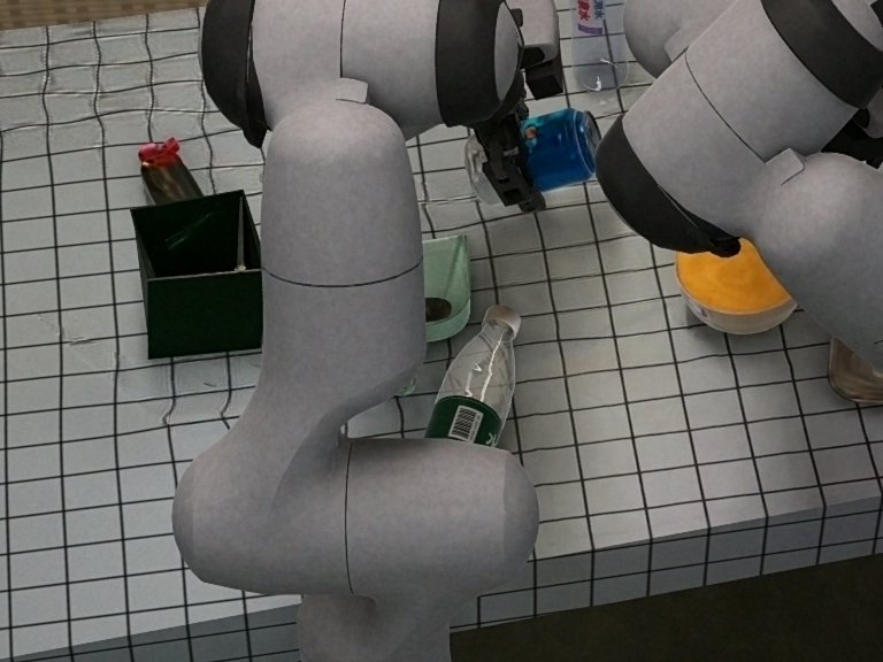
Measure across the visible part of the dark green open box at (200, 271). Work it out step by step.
Physical size ≈ 13.7 cm
Opposite edges: (191, 199), (211, 353)
Size in the image = √((211 - 191)² + (353 - 199)²) = 155 px
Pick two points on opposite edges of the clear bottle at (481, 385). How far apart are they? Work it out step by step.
Physical size ≈ 5.9 cm
Opposite edges: (446, 373), (511, 396)
Size in the image = √((511 - 446)² + (396 - 373)²) = 69 px
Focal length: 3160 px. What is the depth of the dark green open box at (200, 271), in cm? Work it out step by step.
Depth = focal length · physical size / size in the image = 3160 · 13.7 / 155 = 279.3 cm
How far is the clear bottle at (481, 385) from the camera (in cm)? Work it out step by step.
Depth = focal length · physical size / size in the image = 3160 · 5.9 / 69 = 270.2 cm
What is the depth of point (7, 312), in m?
2.835
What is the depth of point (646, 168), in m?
2.103
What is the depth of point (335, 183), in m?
2.075
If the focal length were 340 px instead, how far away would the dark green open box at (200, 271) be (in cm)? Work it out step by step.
Depth = focal length · physical size / size in the image = 340 · 13.7 / 155 = 30.1 cm
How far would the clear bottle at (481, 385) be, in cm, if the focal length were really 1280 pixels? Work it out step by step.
Depth = focal length · physical size / size in the image = 1280 · 5.9 / 69 = 109.4 cm
